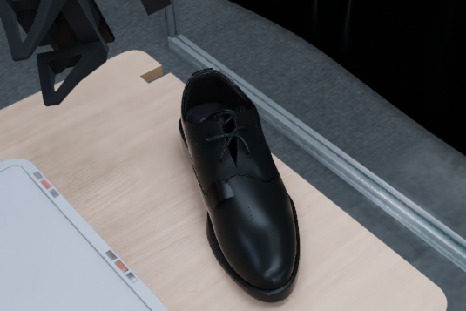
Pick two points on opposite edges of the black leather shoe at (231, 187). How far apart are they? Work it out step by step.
True size ~ 9.0 cm
Endpoints: (202, 196), (279, 174)
Size in the image = sqrt((279 - 202)**2 + (196 - 174)**2) = 80 px
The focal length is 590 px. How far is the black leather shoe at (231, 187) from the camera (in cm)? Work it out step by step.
Depth = focal length * true size / size in the image = 590 * 9.0 / 80 = 66.4 cm
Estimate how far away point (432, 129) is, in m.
1.71
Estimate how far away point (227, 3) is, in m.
2.26
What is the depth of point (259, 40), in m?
2.11
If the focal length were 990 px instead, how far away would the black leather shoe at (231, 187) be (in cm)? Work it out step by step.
Depth = focal length * true size / size in the image = 990 * 9.0 / 80 = 111.4 cm
